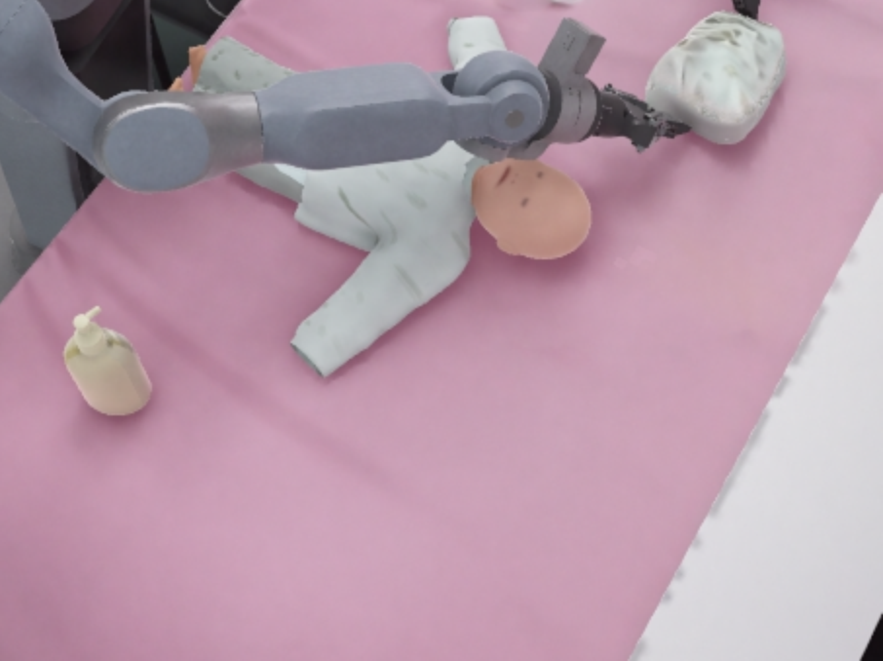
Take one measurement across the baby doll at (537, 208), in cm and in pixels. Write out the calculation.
Actual span ≈ 12.4 cm
Edges: (473, 206), (590, 210)
Span in the image = √((590 - 473)² + (210 - 206)²) = 117 px
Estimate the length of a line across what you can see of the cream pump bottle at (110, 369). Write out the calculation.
Actual span ≈ 7.1 cm
Edges: (78, 386), (138, 356)
Span in the image = √((138 - 78)² + (386 - 356)²) = 67 px
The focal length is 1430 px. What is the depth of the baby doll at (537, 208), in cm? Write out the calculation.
Distance = focal length · actual span / span in the image = 1430 · 12.4 / 117 = 151.6 cm
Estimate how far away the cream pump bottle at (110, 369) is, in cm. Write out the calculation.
Distance = focal length · actual span / span in the image = 1430 · 7.1 / 67 = 151.5 cm
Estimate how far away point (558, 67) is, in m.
1.442
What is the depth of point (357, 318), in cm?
151.4
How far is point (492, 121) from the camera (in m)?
1.389
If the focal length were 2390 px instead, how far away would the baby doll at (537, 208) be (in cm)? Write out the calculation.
Distance = focal length · actual span / span in the image = 2390 · 12.4 / 117 = 253.3 cm
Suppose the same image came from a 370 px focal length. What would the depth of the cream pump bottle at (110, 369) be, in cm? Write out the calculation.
Distance = focal length · actual span / span in the image = 370 · 7.1 / 67 = 39.2 cm
